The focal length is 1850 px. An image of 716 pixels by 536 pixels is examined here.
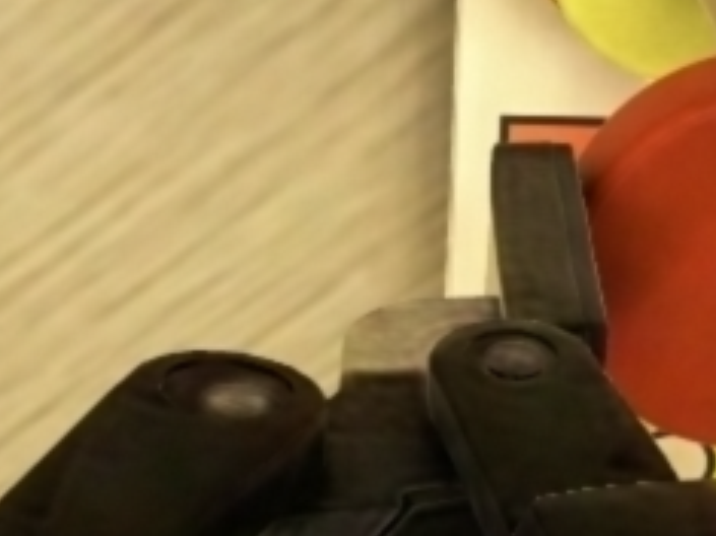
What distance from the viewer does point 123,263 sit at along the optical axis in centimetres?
27.1

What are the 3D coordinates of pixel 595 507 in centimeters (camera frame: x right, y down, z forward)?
(1.3, 1.3, 10.0)

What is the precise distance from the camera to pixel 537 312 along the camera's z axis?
0.134 m

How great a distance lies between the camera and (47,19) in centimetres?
25.4

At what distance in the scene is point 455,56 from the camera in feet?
0.826

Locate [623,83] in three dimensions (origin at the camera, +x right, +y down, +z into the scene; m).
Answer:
(0.035, -0.024, 0.243)

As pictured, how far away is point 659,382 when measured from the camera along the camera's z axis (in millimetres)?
167

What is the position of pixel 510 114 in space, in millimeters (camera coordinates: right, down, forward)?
(20, -21, 246)

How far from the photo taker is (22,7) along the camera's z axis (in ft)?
0.829

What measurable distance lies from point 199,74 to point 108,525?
15.8 cm

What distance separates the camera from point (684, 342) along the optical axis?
0.165 m

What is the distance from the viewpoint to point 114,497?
0.107m

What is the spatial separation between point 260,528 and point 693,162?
0.062m

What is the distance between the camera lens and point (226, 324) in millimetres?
276
